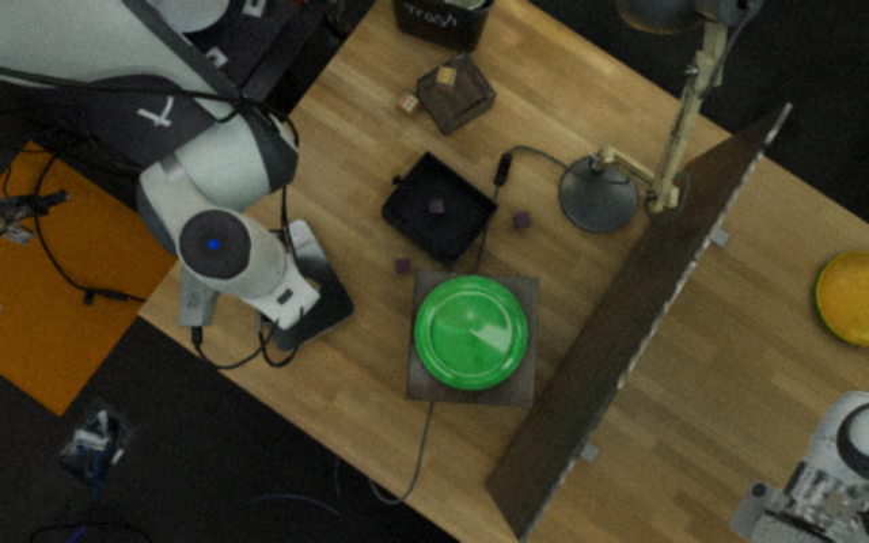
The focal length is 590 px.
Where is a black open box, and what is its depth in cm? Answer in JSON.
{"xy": [399, 211], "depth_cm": 107.5}
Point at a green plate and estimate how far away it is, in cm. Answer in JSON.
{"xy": [454, 330], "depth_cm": 90.6}
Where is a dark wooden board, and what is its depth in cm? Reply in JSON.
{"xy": [516, 500], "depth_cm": 83.1}
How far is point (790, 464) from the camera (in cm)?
105.0
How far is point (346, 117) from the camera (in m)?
1.104
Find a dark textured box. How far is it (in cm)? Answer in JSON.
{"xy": [460, 110], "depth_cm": 105.2}
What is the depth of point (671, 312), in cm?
107.9
